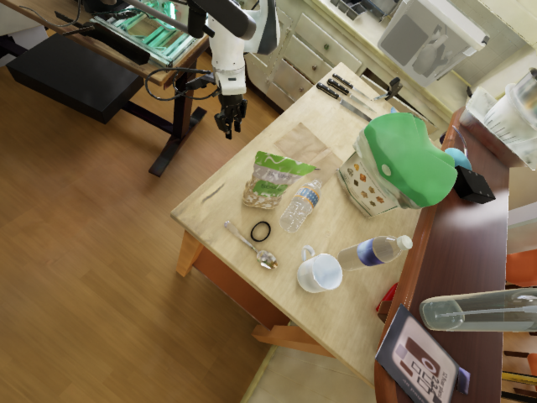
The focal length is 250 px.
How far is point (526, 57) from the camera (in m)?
1.25
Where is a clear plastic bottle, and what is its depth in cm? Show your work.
Location: (296, 209)
Edges: (292, 198), (312, 211)
Span in the image = sqrt((312 - 292)^2 + (211 - 198)^2) = 24 px
Real span ≈ 6.3 cm
Depth = focal length * real span / span in the image = 250 * 6.3 / 24 = 65.6 cm
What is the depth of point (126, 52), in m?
0.84
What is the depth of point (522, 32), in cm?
120.1
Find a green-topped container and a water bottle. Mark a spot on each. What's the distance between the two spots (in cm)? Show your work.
Green-topped container: pixel (412, 171), depth ≈ 61.8 cm
Water bottle: pixel (372, 254), depth ≈ 57.7 cm
Offset in the image plane ≈ 23.0 cm
Depth offset = 61.8 - 57.7 = 4.1 cm
Total distance = sqrt(offset in the image plane^2 + depth offset^2) = sqrt(23.0^2 + 4.1^2) = 23.4 cm
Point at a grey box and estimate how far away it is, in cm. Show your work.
Location: (411, 28)
Edges: (397, 9), (458, 62)
Span in the image = sqrt((458 - 397)^2 + (62 - 9)^2) = 81 px
Real span ≈ 39.3 cm
Depth = focal length * real span / span in the image = 250 * 39.3 / 81 = 121.3 cm
